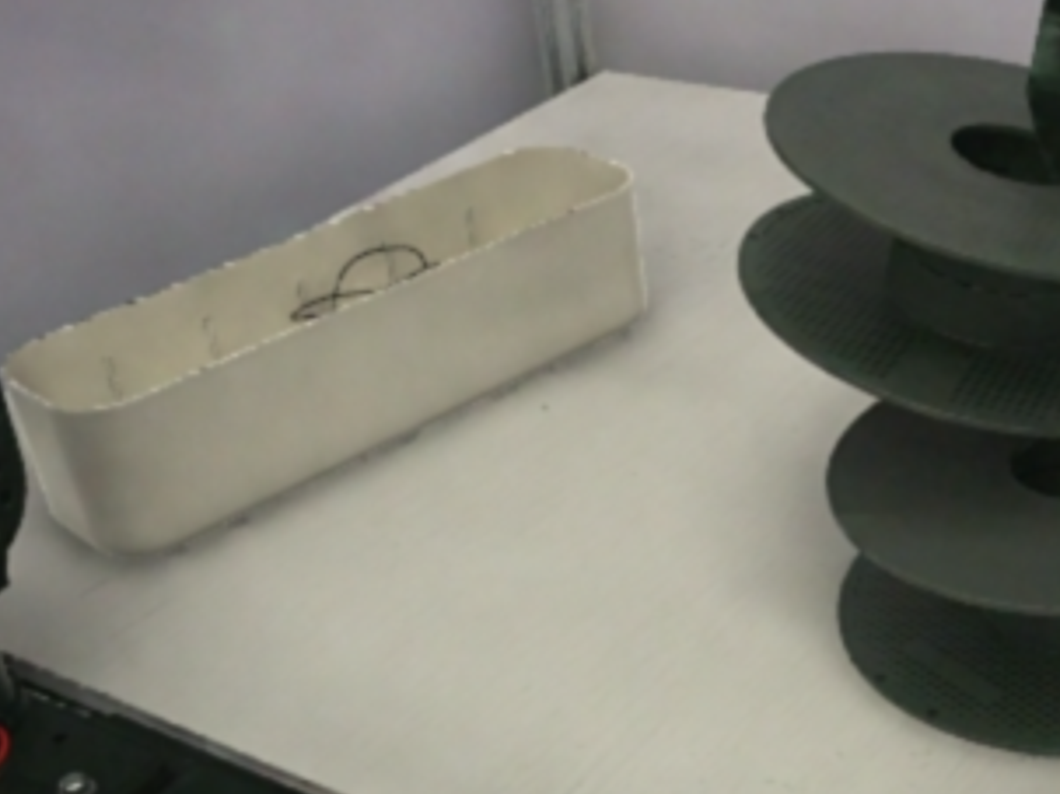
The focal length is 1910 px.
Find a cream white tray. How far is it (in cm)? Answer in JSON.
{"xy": [526, 243], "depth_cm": 97.9}
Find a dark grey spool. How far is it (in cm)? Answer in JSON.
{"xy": [988, 295], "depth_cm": 73.3}
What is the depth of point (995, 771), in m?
0.702
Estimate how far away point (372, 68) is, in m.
1.343
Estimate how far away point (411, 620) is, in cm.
82.2
